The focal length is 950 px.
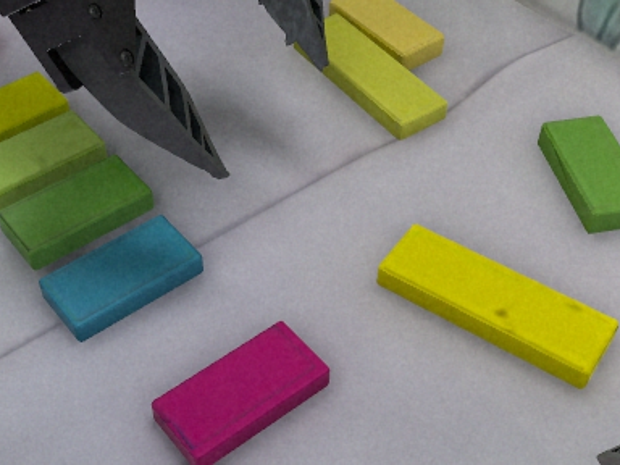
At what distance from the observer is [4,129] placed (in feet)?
1.44

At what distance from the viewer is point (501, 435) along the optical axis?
1.142ft

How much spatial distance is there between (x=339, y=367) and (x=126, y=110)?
4.99 inches

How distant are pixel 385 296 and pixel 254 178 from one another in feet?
0.29

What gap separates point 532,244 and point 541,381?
7.1 centimetres

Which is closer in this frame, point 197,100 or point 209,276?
point 209,276

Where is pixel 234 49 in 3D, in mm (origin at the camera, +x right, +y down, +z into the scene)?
(-40, -97, 503)

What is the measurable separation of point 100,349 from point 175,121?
0.335ft

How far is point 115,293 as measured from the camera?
374 millimetres

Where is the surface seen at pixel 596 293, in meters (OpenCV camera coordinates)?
(0.117, 0.025, 0.395)

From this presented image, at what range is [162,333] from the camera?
375 millimetres

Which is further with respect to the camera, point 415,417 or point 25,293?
point 25,293

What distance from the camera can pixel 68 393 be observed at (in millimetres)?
355

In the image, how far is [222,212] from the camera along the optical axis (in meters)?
0.42

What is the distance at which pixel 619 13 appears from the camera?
19.39 inches

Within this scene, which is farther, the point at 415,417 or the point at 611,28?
the point at 611,28

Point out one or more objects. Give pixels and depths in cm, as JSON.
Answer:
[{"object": "magenta block", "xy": [252, 388], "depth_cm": 34.5}, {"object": "green block", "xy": [94, 196], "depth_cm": 40.9}, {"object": "blue block", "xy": [144, 272], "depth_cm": 38.2}, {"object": "long yellow block", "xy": [480, 299], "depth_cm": 37.5}]

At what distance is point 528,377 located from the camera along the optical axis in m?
0.37
